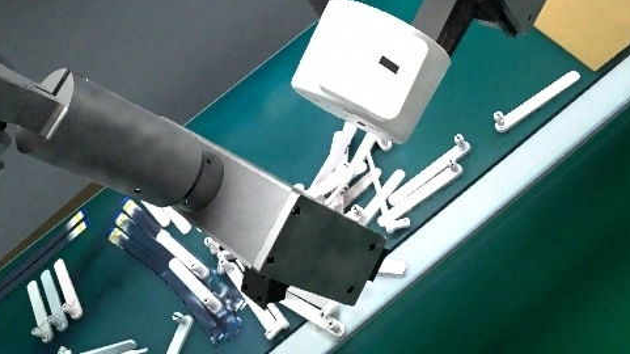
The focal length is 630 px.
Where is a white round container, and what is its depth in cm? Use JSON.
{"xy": [392, 93], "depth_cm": 34.9}
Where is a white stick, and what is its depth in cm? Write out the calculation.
Location: (528, 106)
Endpoints: (495, 124), (579, 78)
Size in the image = √((579 − 495)² + (124 − 78)²) = 96 px
Actual size ≈ 10.1 cm
Distance = focal length × actual size ÷ size in the image = 630 × 10.1 ÷ 96 = 66.3 cm
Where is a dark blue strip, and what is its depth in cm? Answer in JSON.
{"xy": [169, 273], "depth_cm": 74.6}
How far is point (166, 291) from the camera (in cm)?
73.7
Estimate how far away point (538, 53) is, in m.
0.716
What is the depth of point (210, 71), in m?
2.139
